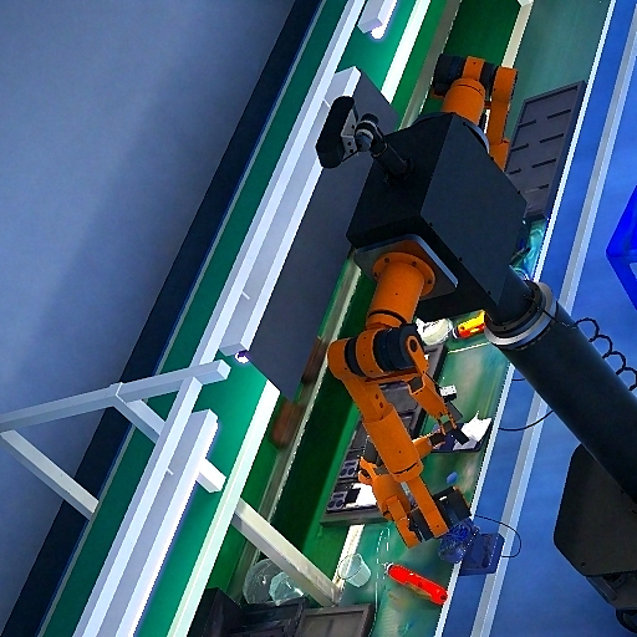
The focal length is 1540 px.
[INFO] the black tray near [335, 521] depth estimate: 3.5 metres.
[INFO] the point at [422, 283] / the dark blue desk fan near [479, 553] distance: 0.7 metres.
[INFO] camera-to-point at [422, 283] distance: 2.9 metres.
[INFO] Euclidean the empty clear cup near [357, 575]–the black tray near [335, 521]: 0.2 metres.
[INFO] the dark blue desk fan near [479, 553] z distance from camera: 3.3 metres.
[INFO] camera-to-empty clear cup near [357, 575] distance: 3.4 metres.
[INFO] sensor-to-point at [559, 321] distance: 3.1 metres.
[INFO] greater camera distance (the point at [381, 567], the point at [582, 225]): The point at [582, 225].
